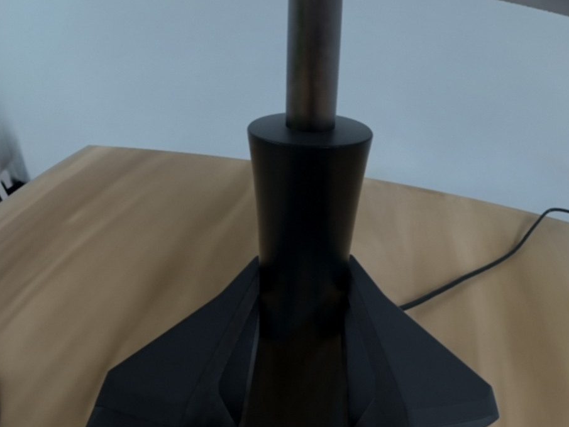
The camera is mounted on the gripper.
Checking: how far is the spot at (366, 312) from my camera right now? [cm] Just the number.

7.0

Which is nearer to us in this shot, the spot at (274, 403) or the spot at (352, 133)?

spot at (352, 133)

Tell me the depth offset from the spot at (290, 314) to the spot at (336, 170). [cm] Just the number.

-2.7

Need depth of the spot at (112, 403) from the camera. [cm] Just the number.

4.1

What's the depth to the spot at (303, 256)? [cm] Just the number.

8.4

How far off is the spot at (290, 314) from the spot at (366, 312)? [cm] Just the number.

3.4

